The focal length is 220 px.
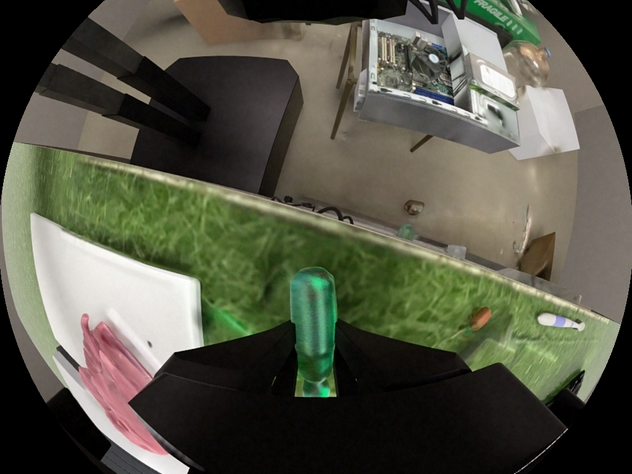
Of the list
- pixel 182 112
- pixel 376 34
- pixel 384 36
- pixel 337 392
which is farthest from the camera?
pixel 182 112

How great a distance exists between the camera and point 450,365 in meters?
0.03

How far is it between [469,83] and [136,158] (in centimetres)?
106.8

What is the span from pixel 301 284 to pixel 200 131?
745mm

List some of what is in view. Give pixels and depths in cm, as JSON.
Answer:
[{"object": "cpu cooler fan", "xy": [424, 65], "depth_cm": 32.1}, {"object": "stool", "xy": [351, 70], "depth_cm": 40.2}, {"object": "green screwdriver", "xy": [311, 357], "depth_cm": 8.5}, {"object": "hard drive", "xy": [478, 78], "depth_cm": 26.3}, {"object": "carton", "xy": [536, 256], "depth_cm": 75.3}]

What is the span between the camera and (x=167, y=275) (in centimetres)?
11.5

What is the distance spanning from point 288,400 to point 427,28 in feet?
2.43

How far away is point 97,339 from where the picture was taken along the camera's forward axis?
0.11m

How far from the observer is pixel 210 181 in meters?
0.63

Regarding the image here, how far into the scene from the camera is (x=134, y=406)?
0.73 inches

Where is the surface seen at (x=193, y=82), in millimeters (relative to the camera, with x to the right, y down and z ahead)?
(-451, -569, 575)

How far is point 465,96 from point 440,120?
9.6 centimetres

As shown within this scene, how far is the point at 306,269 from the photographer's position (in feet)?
0.30

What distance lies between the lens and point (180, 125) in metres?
0.49

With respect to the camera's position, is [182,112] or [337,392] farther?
[182,112]

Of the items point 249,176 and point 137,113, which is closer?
point 137,113

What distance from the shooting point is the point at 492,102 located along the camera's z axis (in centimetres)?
28.7

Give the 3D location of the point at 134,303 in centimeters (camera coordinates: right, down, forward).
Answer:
(-13.6, 5.0, 11.8)
